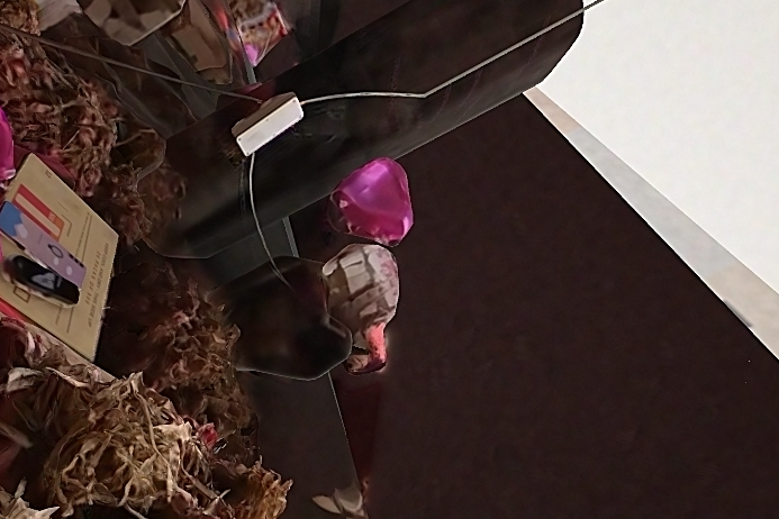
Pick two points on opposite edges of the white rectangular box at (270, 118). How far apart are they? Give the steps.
Actual size ≈ 18.6 cm
Edges: (236, 143), (297, 100)
Size in the image = sqrt((297 - 236)^2 + (143 - 100)^2) = 75 px
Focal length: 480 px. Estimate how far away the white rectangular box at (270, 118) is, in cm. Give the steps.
Depth = focal length * actual size / size in the image = 480 * 18.6 / 75 = 119.0 cm
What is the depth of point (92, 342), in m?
0.842
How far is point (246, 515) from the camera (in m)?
0.560
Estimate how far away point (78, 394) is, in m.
0.400
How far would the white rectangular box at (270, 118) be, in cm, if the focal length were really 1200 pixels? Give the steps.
Depth = focal length * actual size / size in the image = 1200 * 18.6 / 75 = 297.6 cm
